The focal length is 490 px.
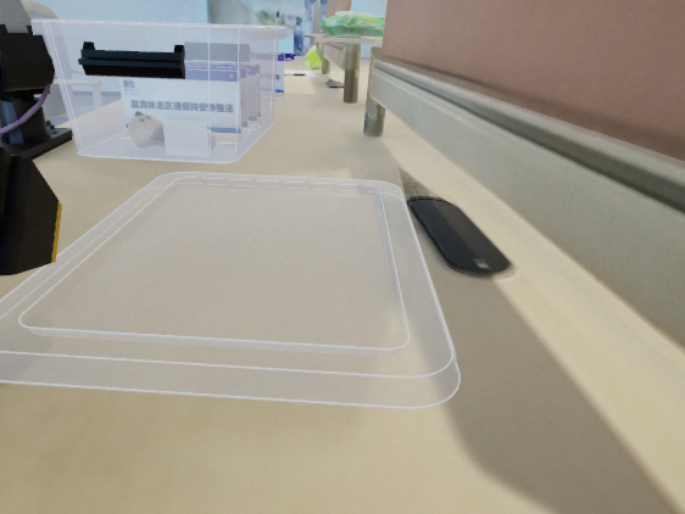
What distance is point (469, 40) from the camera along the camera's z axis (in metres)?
0.455

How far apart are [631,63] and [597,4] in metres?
0.050

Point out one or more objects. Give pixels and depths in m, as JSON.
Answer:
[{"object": "green pack", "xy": [366, 28], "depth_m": 1.221}, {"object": "clear plastic box lid", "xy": [316, 252], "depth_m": 0.416}, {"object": "black cable grommet", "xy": [456, 234], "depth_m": 0.493}]

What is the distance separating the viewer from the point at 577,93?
286 mm

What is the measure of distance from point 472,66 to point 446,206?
0.552 ft

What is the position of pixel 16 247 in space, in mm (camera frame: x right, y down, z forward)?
(-159, -4, 230)

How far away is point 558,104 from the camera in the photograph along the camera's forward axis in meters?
0.304

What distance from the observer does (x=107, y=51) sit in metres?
0.621

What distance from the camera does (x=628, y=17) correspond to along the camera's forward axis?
248 millimetres

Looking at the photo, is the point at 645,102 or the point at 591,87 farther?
the point at 591,87

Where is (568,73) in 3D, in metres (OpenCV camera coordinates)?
(0.127, -0.103, 0.295)

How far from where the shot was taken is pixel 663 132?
0.724 feet

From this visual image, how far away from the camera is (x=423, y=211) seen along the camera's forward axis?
553 mm

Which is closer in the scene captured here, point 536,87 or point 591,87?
point 591,87

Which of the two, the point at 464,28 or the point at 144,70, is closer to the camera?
the point at 464,28

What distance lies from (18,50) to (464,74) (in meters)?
0.592

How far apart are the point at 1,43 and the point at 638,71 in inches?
28.84

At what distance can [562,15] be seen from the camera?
1.002 feet
